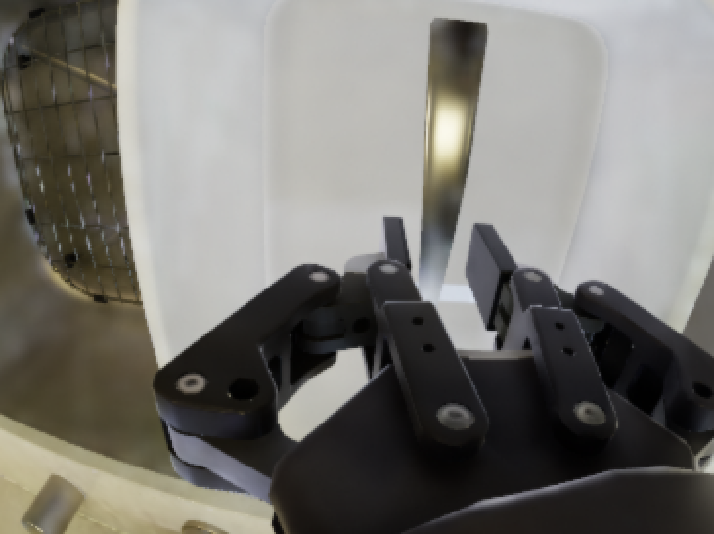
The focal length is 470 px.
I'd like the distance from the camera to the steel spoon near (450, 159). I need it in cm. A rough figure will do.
15 cm.

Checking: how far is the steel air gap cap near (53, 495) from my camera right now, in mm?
346 mm.

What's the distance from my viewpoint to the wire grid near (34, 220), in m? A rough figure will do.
0.50 m.

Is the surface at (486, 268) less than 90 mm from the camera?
No.

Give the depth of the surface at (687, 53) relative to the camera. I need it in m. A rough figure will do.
0.18 m.

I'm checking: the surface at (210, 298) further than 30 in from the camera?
No.

